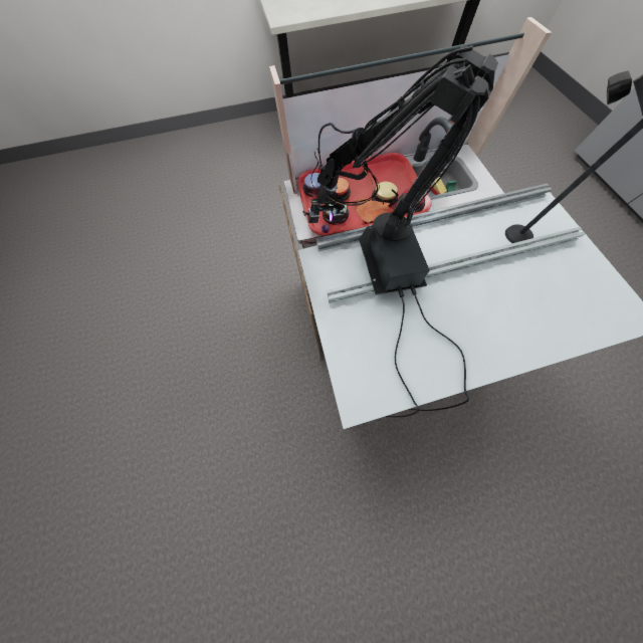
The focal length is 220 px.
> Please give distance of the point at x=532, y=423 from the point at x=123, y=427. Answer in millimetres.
roughly 2205mm
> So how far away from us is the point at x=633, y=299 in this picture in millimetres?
610mm.
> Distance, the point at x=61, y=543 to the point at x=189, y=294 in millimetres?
1361mm or so.
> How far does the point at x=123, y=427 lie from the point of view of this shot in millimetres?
Depth: 1235mm.
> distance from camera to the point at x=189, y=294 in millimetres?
It's roughly 1515mm from the lens.
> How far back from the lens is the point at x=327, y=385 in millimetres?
It's 1272mm away.
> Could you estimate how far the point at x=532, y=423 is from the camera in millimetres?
Depth: 1164mm.
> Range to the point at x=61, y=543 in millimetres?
1064mm.
